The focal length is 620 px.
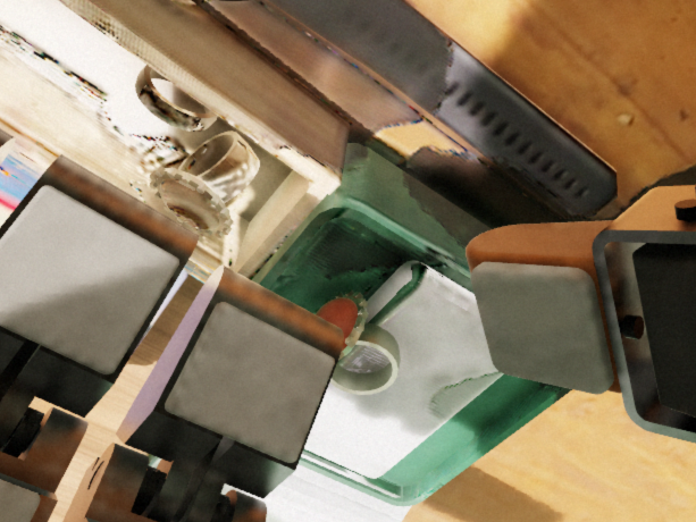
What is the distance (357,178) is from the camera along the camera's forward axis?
16.8 cm

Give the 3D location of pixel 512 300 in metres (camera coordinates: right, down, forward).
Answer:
(0.029, 0.007, 0.108)

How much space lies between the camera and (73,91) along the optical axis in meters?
0.18

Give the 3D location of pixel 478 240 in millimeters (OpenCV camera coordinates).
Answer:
(26, -4, 122)

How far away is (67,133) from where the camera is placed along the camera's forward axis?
0.566 feet

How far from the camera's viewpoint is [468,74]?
167 millimetres

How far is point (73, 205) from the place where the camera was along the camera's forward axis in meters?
0.11

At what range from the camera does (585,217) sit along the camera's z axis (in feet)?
0.65

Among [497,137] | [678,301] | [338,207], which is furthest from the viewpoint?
[497,137]

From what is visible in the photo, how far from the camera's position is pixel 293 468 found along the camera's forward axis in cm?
12.2

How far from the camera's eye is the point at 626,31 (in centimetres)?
15.9

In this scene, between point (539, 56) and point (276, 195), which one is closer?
point (539, 56)

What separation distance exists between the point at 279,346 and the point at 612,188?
0.12 m

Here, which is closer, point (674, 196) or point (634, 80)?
point (674, 196)

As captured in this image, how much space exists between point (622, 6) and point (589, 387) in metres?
0.11

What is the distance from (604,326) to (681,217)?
0.02 m

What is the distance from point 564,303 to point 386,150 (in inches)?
3.93
